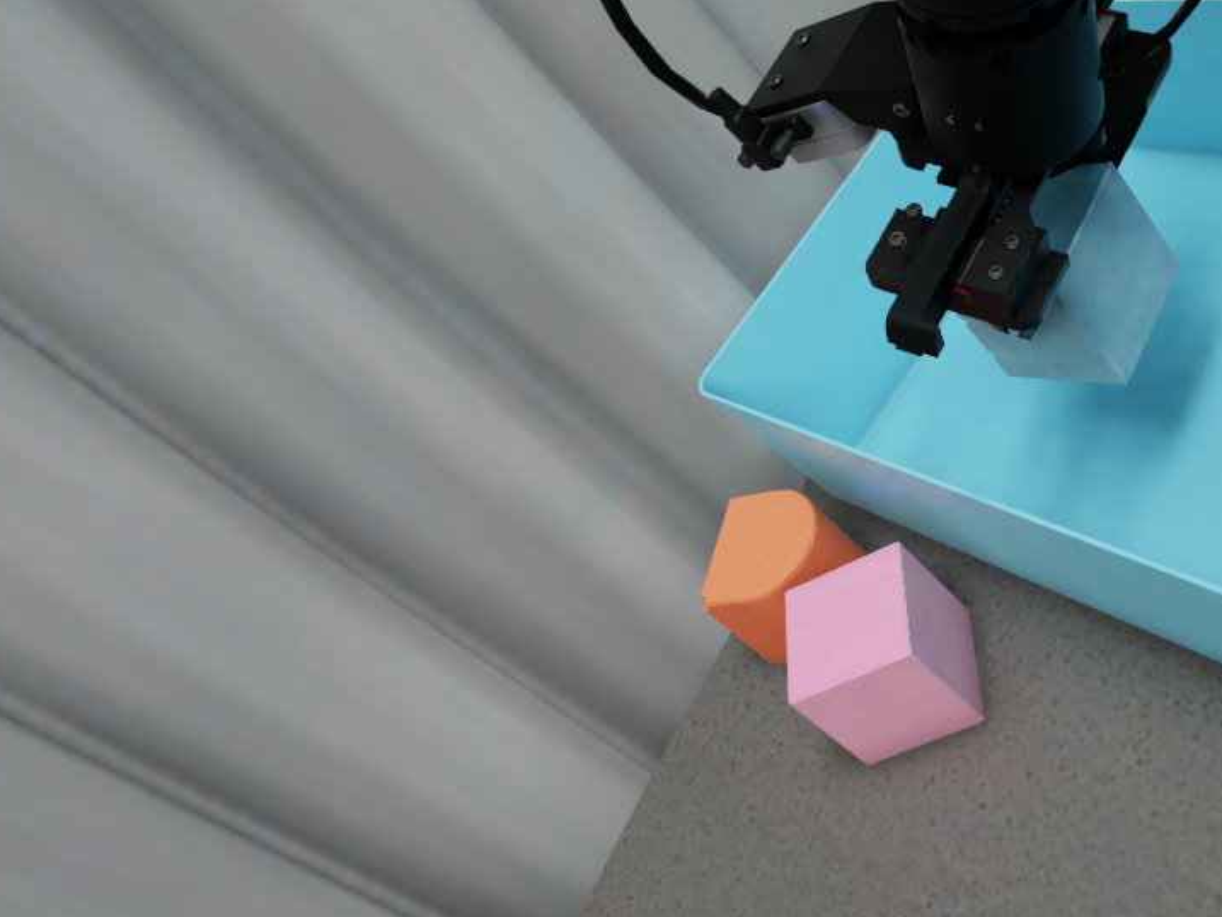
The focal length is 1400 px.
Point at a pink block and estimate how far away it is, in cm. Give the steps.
Position in the image: (873, 672)
Opposite edges: (844, 566), (913, 748)
Span in pixels = √((913 − 844)² + (748 − 566)²) = 195 px
Real span ≈ 7.8 cm
Distance from the camera = focal length × real span / span in pixels = 1400 × 7.8 / 195 = 56.0 cm
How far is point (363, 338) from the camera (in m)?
0.557
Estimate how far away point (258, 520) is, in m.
0.532
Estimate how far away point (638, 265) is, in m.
0.650
